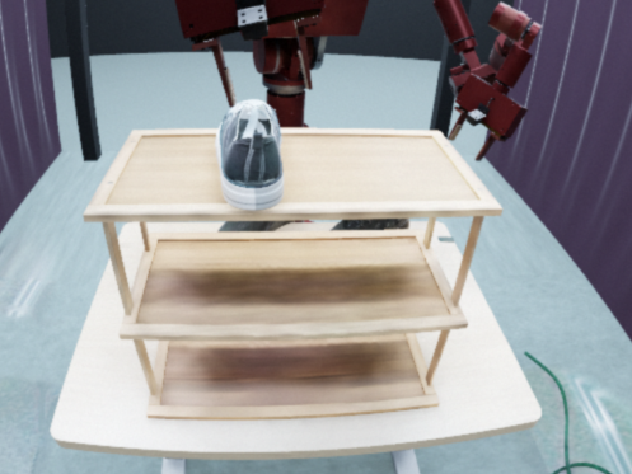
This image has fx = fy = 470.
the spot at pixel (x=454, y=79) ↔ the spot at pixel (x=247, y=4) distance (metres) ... 0.826
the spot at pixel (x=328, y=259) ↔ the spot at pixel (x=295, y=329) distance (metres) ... 0.160
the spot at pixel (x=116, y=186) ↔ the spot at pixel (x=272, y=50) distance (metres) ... 0.658
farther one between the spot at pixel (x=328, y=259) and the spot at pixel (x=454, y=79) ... spot at pixel (x=454, y=79)
